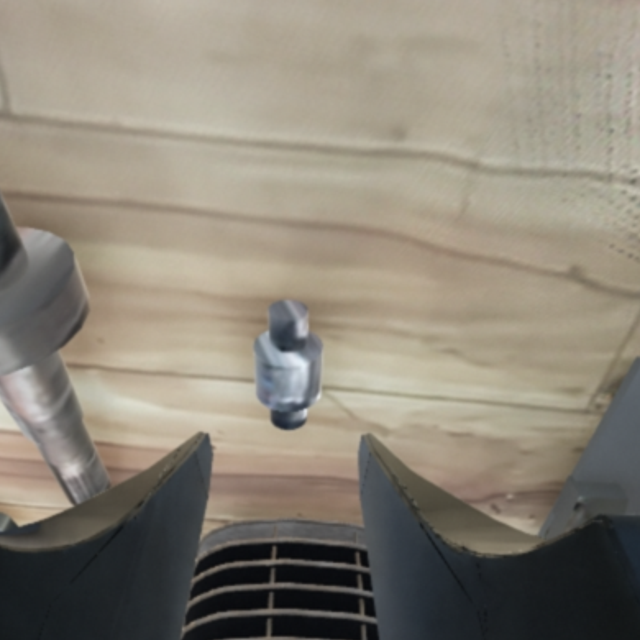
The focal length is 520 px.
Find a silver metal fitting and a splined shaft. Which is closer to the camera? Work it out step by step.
Silver metal fitting: pixel (286, 383), depth ~ 16.0 cm
Splined shaft: pixel (4, 278), depth ~ 12.8 cm
Comparison: 12.8 < 16.0
Closer to the camera: splined shaft
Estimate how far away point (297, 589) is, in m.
0.191
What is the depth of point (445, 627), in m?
0.073
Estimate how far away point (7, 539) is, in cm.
7.1
